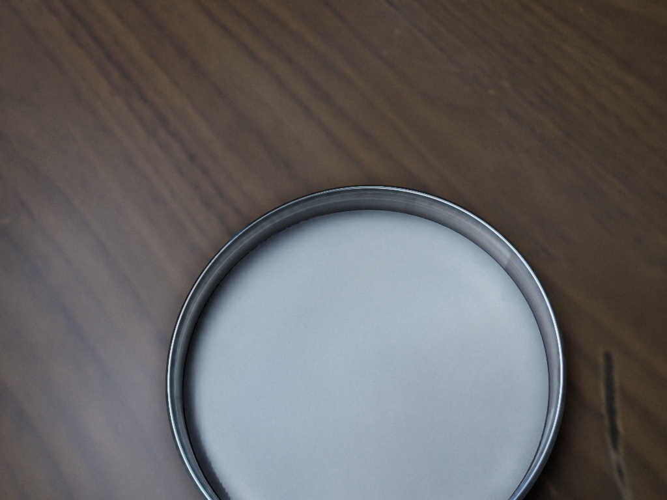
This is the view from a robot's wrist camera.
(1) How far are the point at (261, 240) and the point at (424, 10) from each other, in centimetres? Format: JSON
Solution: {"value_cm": 8.7}
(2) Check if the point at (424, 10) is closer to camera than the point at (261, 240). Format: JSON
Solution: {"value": false}
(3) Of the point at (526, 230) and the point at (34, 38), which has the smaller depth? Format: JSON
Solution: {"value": "point at (526, 230)"}
